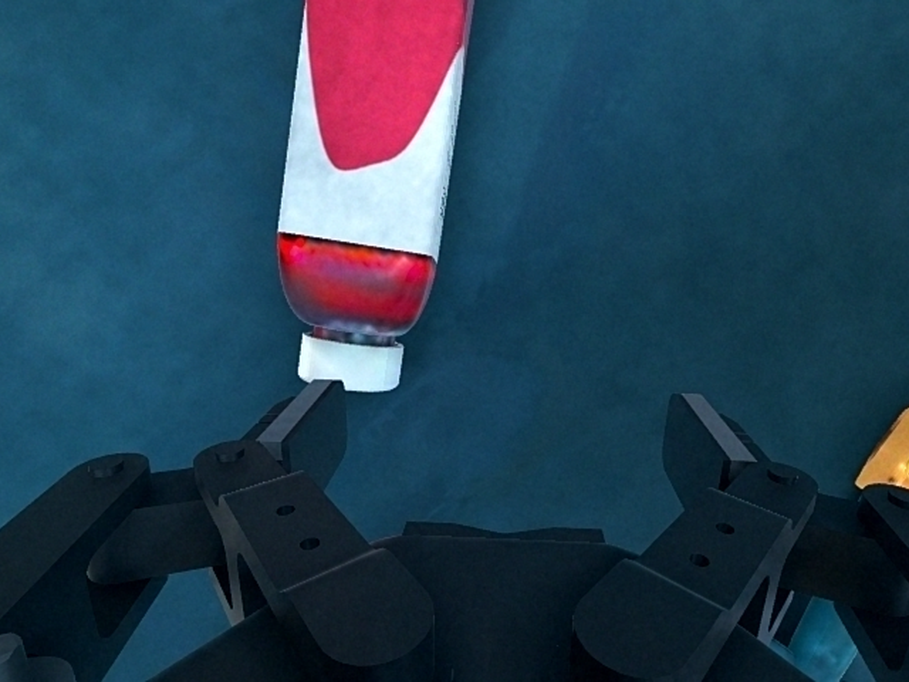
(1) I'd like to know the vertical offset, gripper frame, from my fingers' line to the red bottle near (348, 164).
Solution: 6.5 cm up
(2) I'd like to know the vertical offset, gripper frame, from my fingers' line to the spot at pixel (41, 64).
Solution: 10.4 cm up
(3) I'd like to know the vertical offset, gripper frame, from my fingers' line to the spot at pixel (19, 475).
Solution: 6.1 cm down
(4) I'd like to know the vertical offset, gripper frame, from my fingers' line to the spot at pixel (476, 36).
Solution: 11.8 cm up
